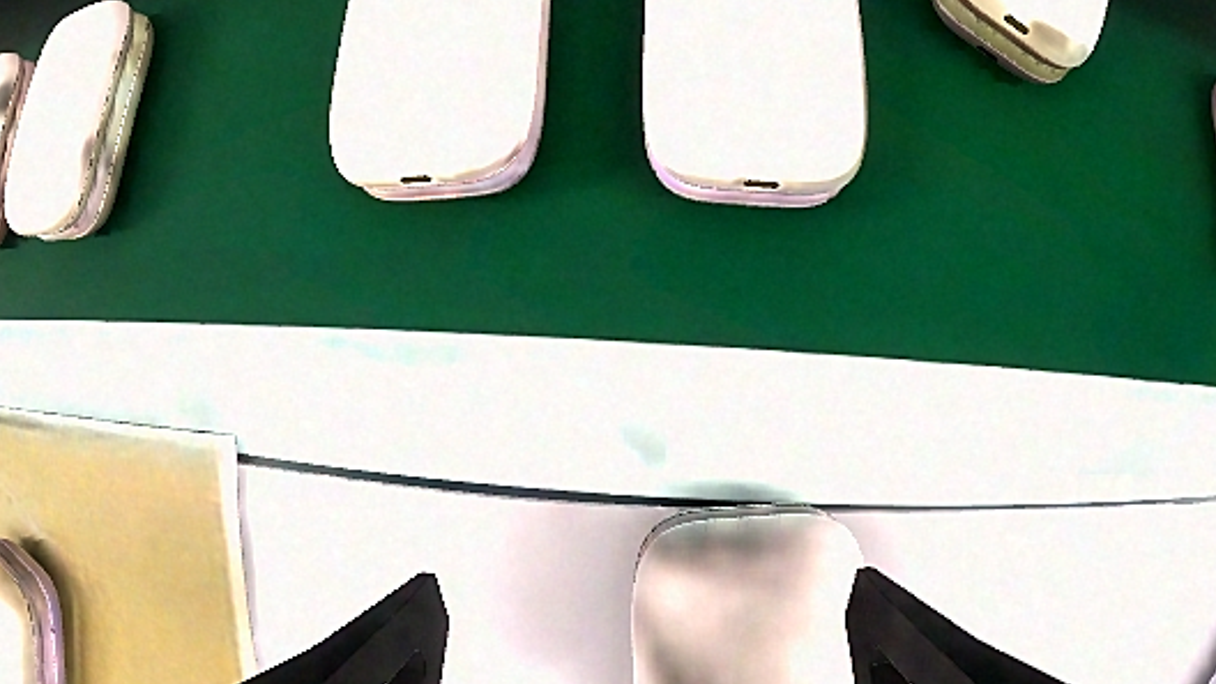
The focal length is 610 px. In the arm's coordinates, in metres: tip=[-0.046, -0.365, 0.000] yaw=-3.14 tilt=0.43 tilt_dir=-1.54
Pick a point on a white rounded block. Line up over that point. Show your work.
White rounded block: at (97, 208)
Spot straight below the gripper: (648, 558)
Error right in the picture: about -0.199 m
Error up in the picture: about 0.105 m
Picture right, in the arm's axes = (cos(yaw), sin(yaw)) = (cos(-3.14), sin(-3.14)) = (-1.000, -0.002)
Picture up, in the arm's axes = (-sin(yaw), cos(yaw)) = (0.002, -1.000)
Move = error right * picture right + error up * picture up = -0.199 * (-1.000, -0.002) + 0.105 * (0.002, -1.000) = (0.199, -0.105) m
Goal = tip + move = (-0.046, -0.365) + (0.199, -0.105) = (0.153, -0.470) m
Distance to move = sqrt(0.199^2 + (-0.105)^2) = 0.225 m
Lined up before the move (within 0.02 m)? 0.225 >= 0.02, so no
